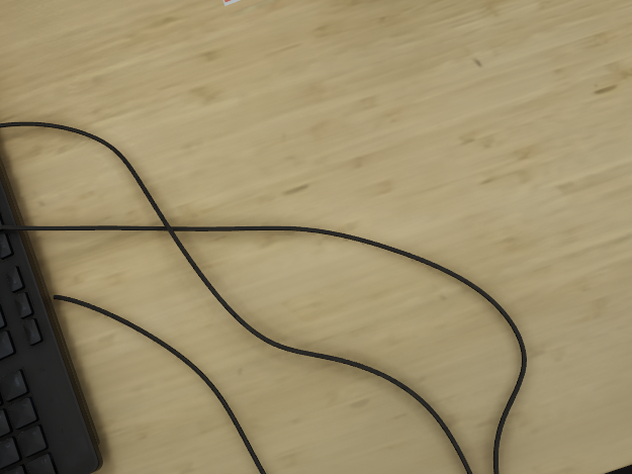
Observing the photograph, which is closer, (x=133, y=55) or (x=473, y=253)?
(x=473, y=253)

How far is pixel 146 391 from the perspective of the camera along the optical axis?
0.501 meters

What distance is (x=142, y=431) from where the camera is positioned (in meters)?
0.496

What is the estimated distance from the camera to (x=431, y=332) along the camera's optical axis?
1.617ft

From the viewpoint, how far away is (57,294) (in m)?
0.520

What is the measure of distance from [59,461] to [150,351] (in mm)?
88

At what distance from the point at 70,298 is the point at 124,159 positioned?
104 millimetres

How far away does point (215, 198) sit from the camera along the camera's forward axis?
1.720 ft

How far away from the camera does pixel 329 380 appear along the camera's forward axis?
492 millimetres

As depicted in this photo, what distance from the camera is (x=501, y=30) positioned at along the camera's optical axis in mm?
531

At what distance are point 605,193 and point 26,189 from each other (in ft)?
1.330

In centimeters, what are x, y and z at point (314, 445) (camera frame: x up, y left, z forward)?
(-13.7, 0.1, 48.5)

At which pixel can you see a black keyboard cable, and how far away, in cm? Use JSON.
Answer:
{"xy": [194, 265], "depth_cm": 49.5}

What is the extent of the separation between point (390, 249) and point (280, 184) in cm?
9.0

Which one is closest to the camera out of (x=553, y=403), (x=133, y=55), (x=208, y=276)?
(x=553, y=403)

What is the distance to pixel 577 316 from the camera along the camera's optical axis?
48.6cm

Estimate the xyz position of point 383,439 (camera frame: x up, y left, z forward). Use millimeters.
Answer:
(-132, -44, 482)

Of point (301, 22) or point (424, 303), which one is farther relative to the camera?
point (301, 22)
